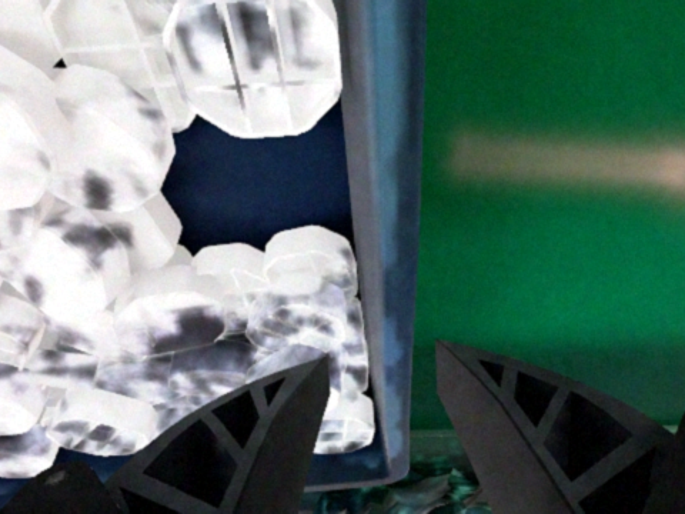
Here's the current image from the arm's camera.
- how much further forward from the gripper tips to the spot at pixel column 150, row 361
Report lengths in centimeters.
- 10.0 cm
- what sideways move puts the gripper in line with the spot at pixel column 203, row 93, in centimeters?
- 5.1 cm to the left
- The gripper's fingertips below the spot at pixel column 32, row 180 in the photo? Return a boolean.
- true
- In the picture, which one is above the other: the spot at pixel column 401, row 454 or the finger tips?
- the finger tips
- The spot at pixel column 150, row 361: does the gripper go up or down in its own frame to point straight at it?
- down
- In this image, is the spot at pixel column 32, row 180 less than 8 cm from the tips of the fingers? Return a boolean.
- false
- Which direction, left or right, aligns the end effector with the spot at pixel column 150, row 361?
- left
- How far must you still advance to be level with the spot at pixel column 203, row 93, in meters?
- 0.033 m
